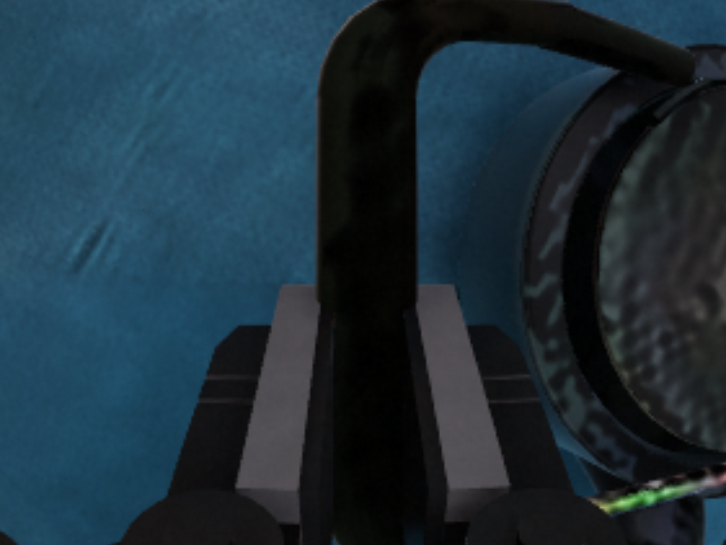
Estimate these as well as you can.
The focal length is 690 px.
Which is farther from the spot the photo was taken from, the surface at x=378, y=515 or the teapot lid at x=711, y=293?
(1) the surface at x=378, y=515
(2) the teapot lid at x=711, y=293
2
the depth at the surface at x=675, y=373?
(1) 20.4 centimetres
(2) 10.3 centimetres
2
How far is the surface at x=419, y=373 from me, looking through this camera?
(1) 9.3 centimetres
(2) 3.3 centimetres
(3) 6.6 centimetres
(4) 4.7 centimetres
3
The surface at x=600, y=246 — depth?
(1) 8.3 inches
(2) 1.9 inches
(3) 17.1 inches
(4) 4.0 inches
4
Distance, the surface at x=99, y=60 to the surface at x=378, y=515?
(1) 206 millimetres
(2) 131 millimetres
2
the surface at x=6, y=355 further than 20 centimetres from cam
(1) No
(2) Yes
1
